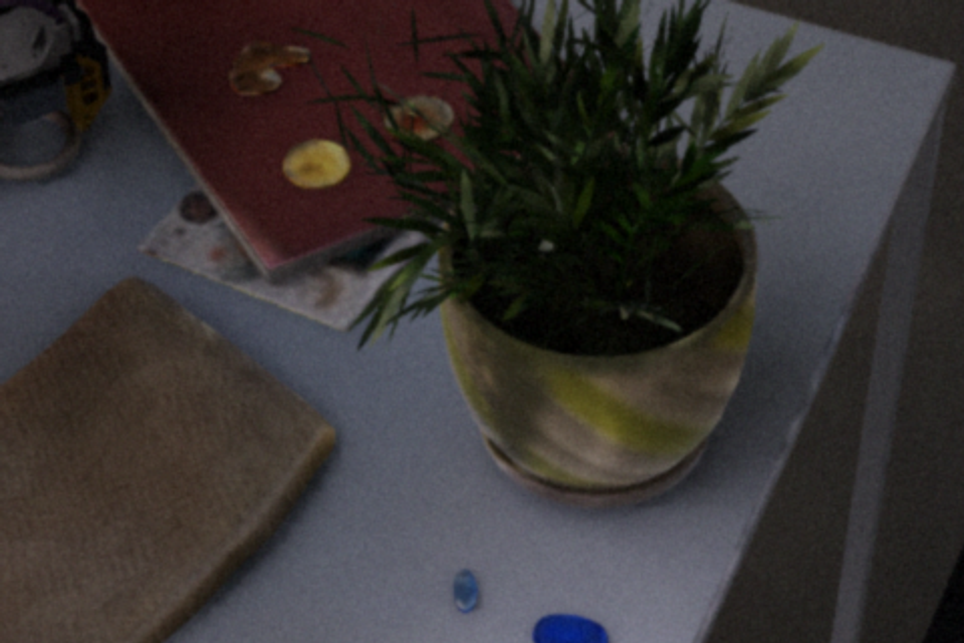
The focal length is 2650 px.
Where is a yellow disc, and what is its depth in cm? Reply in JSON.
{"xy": [326, 171], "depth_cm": 171.8}
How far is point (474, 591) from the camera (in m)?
1.52
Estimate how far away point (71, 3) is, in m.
1.69
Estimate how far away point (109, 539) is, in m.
1.52
